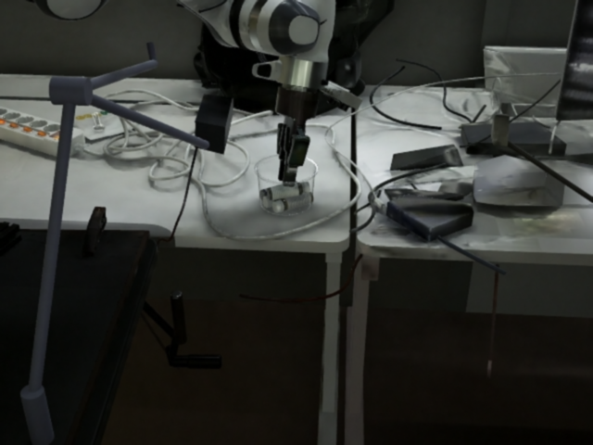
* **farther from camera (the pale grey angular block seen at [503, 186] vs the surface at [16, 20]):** the surface at [16, 20]
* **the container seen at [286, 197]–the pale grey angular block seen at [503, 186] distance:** 0.4 m
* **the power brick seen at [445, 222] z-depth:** 1.4 m
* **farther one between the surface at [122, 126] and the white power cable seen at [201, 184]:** the surface at [122, 126]
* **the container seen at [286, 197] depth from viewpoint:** 1.4 m
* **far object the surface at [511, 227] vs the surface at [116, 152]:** the surface at [116, 152]
